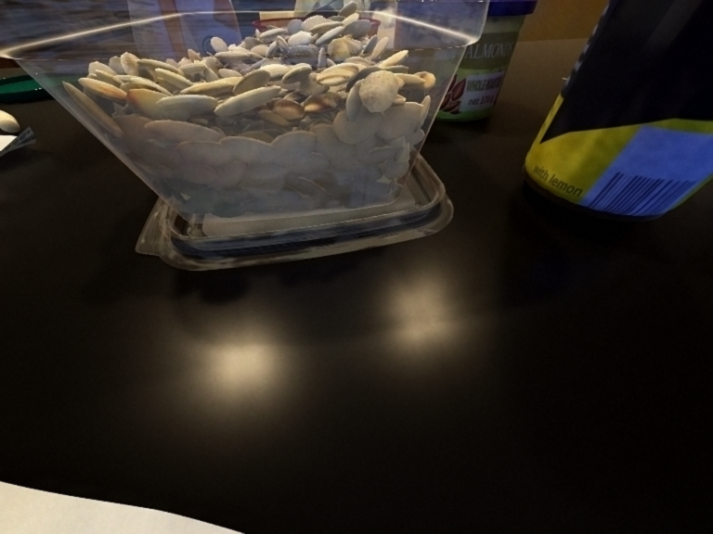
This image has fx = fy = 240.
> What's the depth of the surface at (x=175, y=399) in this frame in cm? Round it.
Maybe 6 centimetres.
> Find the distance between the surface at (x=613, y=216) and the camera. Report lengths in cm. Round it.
9 centimetres from the camera.
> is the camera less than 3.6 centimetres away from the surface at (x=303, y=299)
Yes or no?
No
